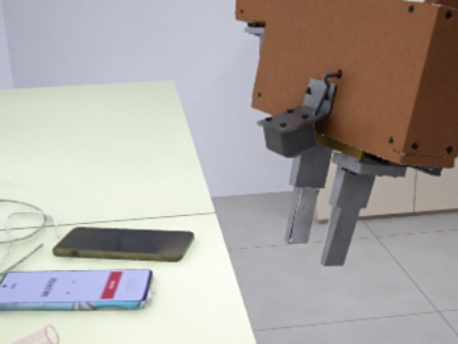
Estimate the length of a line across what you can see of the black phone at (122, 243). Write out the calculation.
True size ≈ 16.4 cm
Edges: (59, 241), (189, 246)
Size in pixels = √((189 - 59)² + (246 - 241)²) = 130 px
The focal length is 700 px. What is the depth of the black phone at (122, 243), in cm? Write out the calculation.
Distance = focal length · true size / size in pixels = 700 · 16.4 / 130 = 88.3 cm
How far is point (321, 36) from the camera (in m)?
0.430
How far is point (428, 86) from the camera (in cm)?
36.5
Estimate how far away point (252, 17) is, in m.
0.834
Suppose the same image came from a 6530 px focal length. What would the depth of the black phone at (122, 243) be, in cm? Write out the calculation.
Distance = focal length · true size / size in pixels = 6530 · 16.4 / 130 = 823.8 cm
